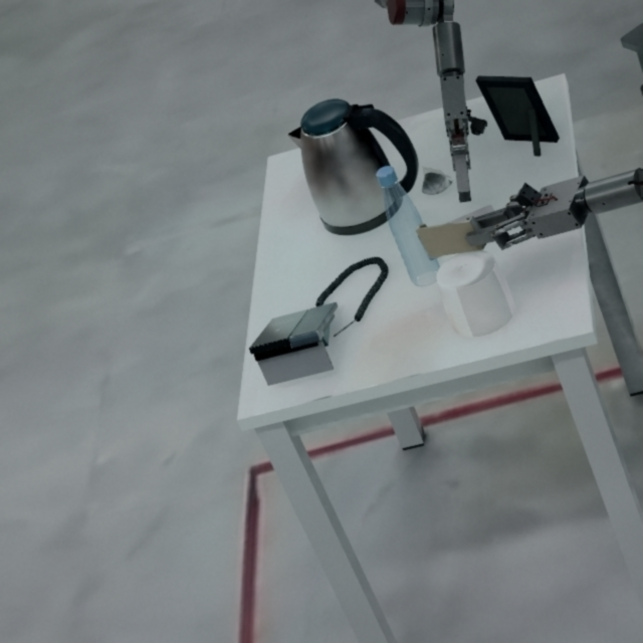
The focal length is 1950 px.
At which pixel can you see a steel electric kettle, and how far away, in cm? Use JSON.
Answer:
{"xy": [349, 207], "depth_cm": 350.1}

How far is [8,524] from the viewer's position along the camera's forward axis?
4.542 m

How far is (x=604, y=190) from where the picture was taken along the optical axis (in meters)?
2.916

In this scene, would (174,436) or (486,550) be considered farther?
(174,436)

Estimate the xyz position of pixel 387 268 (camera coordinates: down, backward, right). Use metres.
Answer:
(-0.092, -3.407, 0.115)

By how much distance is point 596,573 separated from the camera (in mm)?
3770

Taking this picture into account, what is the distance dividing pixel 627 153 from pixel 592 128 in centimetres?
17.7

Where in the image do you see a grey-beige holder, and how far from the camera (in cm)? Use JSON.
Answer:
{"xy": [450, 236], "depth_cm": 311.8}

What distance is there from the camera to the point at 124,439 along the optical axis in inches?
182.97

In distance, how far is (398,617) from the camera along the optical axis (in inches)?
152.09

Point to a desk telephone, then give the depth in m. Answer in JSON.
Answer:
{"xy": [271, 350], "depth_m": 3.198}

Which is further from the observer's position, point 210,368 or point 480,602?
point 210,368

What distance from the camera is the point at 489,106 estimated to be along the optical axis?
11.688ft

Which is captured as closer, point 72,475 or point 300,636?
point 300,636

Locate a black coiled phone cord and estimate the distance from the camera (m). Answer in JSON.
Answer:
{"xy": [355, 265], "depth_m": 3.445}

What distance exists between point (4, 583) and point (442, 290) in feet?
5.415

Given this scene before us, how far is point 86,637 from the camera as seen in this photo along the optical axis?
4139 millimetres

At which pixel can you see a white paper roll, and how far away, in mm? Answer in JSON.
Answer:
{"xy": [466, 280], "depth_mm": 3133}

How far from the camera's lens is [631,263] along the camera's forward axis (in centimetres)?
449.7

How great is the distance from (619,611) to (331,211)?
0.933 meters

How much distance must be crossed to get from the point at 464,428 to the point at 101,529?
85.7 centimetres

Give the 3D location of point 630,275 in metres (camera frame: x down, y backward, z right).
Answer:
(-0.105, -4.463, 0.706)
